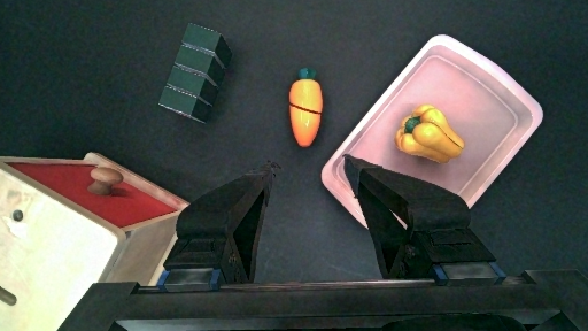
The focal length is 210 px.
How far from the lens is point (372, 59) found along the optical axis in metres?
0.247

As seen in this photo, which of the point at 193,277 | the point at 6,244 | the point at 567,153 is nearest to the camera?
the point at 193,277

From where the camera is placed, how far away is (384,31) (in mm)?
247

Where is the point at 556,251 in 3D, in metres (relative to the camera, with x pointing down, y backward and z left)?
(0.095, -0.232, -0.292)

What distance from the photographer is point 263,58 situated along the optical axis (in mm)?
254

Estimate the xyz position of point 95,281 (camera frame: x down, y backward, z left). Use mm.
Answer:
(79, -143, 136)

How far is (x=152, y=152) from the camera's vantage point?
10.13 inches

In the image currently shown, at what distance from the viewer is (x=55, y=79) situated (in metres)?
0.266

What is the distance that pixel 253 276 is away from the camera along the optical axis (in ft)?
0.361

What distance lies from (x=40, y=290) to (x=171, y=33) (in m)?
0.277

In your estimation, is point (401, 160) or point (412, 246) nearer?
point (412, 246)

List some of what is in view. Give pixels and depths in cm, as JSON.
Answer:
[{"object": "dark green block", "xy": [179, 100], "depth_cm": 21.7}, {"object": "yellow pepper", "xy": [436, 116], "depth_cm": 19.0}]

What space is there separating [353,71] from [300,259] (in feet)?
0.755

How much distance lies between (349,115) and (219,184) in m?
0.176

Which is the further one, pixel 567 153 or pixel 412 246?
pixel 567 153

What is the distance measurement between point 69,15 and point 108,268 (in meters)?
0.330

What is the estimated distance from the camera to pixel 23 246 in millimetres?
146

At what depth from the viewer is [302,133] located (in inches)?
8.68
